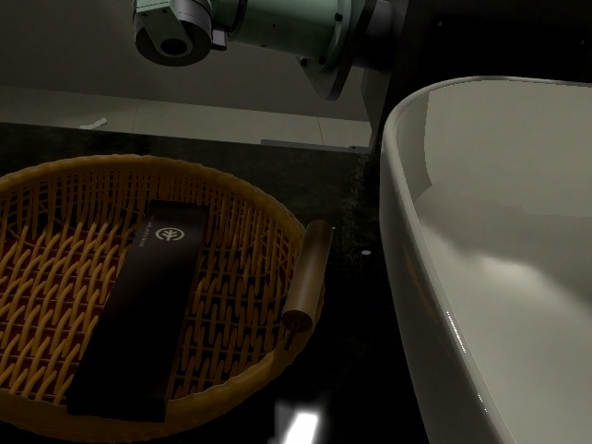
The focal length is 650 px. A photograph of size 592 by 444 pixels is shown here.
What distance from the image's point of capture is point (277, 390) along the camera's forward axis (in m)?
0.340

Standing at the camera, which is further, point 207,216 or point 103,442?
point 207,216

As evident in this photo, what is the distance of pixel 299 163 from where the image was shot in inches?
20.71

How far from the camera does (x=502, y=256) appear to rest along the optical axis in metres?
0.393

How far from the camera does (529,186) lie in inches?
16.40

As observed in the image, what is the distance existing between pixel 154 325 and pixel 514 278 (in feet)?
0.695

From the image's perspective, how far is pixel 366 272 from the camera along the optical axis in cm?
42.7

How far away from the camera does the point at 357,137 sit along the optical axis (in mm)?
2184

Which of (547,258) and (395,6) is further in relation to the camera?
(395,6)

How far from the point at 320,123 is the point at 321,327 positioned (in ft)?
6.197

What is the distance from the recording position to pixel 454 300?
34.0 centimetres

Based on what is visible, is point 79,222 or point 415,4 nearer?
point 79,222

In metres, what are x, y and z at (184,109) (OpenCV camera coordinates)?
(-0.366, -0.371, 2.171)

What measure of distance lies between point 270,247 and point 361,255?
2.90 inches

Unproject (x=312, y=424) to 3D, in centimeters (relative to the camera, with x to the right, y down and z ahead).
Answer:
(0.8, 10.3, 32.5)

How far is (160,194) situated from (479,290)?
8.30 inches

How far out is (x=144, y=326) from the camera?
300 millimetres
